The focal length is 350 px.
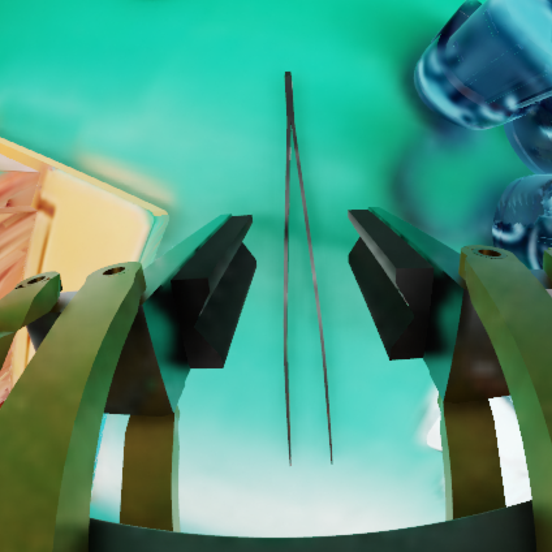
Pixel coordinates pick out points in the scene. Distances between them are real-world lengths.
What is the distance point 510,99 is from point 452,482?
11.6 cm

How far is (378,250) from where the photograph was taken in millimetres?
77

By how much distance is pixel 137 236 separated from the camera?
0.132 m

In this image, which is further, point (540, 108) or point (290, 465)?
point (290, 465)

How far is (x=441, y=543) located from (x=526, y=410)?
1.2 centimetres

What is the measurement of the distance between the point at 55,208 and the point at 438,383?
0.154m

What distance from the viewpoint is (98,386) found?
0.092 feet

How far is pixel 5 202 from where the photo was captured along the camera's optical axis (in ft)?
0.375

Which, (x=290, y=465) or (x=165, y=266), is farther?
(x=290, y=465)

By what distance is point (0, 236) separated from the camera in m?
0.114

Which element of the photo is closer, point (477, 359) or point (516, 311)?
point (516, 311)

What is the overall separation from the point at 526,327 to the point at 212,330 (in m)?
0.060

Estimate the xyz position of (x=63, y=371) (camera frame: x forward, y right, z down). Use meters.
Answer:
(0.027, -0.019, 0.008)

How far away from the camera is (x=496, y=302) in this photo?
0.109 ft

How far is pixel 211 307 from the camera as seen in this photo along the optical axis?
0.261 ft

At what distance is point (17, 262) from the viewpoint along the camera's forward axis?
131 millimetres

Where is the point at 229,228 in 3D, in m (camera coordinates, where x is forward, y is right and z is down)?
(0.106, -0.014, -0.014)

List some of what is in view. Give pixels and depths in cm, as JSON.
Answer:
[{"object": "blue cylinder", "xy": [473, 64], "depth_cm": 8.5}, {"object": "black tweezers", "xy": [289, 112], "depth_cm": 12.7}]
